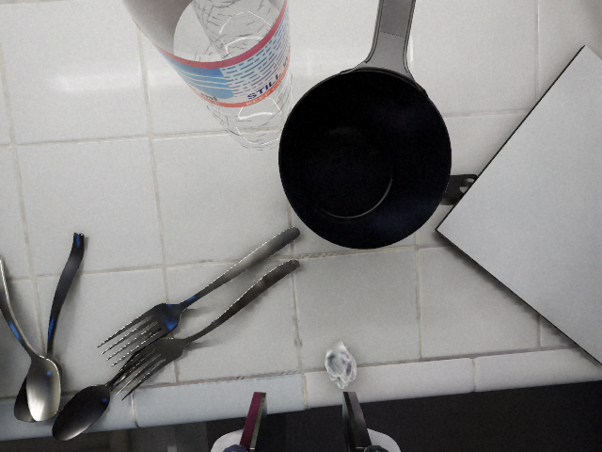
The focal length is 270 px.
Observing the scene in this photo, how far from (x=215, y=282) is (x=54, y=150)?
17.4 cm

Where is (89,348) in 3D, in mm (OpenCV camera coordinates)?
(-185, 108, 237)

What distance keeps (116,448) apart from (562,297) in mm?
598

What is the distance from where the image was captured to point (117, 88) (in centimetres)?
22.2

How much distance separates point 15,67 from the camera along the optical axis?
218 millimetres

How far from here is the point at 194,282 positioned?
23.6 centimetres

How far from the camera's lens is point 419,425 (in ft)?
4.110

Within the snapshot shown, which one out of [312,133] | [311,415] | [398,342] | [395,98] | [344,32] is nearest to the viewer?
[395,98]

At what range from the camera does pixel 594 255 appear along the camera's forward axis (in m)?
0.237

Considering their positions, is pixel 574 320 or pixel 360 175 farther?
pixel 574 320

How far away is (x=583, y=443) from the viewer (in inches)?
50.73

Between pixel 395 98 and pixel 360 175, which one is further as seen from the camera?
pixel 360 175

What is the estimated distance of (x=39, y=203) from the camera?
0.226m

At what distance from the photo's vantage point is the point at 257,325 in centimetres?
24.0

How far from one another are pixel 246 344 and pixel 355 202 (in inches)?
6.22

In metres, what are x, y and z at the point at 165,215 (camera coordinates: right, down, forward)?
(-0.116, -0.009, 0.231)

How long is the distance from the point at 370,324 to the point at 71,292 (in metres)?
0.263
